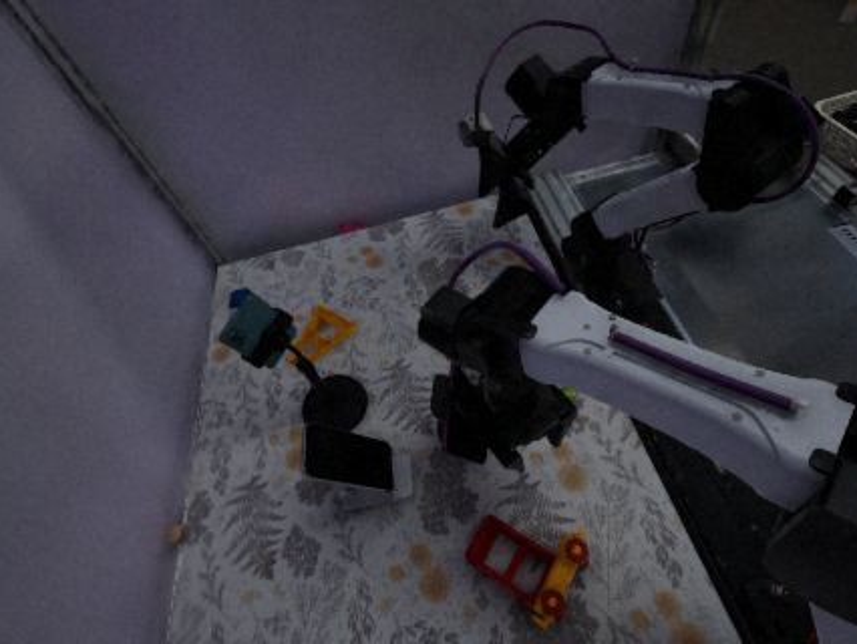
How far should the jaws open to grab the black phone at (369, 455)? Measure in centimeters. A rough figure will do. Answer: About 7 centimetres.
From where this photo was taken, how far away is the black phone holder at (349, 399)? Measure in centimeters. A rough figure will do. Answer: About 75 centimetres.
